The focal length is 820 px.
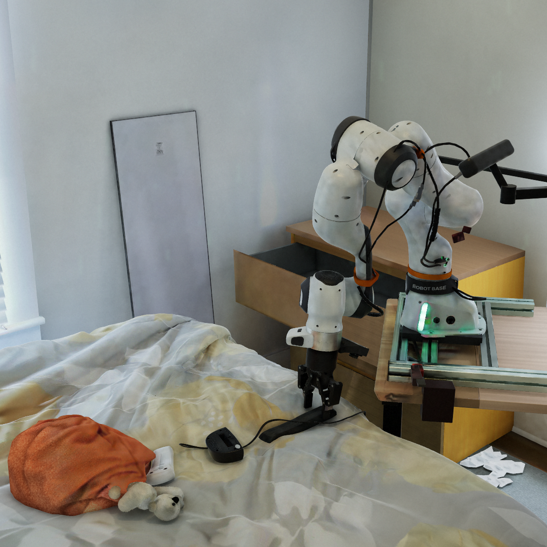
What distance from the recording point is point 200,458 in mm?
1884

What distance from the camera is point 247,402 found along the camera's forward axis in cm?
202.5

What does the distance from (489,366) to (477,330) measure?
15.4 centimetres

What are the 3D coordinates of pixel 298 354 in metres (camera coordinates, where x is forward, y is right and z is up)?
(3.454, 0.107, -0.340)

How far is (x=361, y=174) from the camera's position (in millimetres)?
1821

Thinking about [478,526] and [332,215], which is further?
[332,215]

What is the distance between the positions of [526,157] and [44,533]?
211.0 centimetres

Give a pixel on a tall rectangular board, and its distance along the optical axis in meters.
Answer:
(169, 213), 2.995 meters

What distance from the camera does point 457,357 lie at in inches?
83.56

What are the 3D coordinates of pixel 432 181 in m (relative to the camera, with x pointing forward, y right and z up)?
(1.944, 0.377, 0.218)

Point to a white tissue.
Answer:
[496, 455]

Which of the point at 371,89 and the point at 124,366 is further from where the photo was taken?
the point at 371,89

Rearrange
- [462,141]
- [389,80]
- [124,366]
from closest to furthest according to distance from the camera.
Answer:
[124,366] < [462,141] < [389,80]

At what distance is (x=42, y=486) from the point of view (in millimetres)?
1687

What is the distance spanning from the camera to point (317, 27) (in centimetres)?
324.5

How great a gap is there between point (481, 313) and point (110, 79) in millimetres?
1439

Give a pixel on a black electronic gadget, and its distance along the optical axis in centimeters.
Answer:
(222, 447), 185.8 centimeters

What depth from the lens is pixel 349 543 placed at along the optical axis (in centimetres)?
154.1

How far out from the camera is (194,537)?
1.60 metres

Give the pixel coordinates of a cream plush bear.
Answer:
(157, 502)

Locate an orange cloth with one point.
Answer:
(52, 470)

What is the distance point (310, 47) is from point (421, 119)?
53.3cm

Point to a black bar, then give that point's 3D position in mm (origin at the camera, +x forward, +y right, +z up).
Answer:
[290, 426], at (1968, 42, -366)
